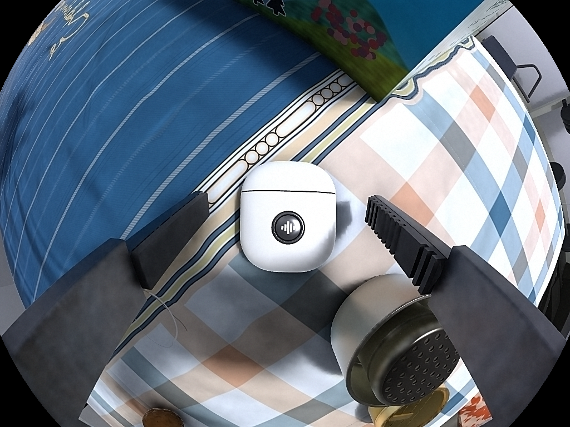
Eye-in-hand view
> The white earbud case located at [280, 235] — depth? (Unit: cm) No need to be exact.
9 centimeters
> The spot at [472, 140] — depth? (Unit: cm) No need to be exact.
12 centimeters
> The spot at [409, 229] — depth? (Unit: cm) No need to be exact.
6 centimeters
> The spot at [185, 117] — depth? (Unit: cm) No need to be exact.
12 centimeters
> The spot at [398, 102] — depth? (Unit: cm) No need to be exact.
12 centimeters
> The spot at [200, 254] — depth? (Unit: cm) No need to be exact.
12 centimeters
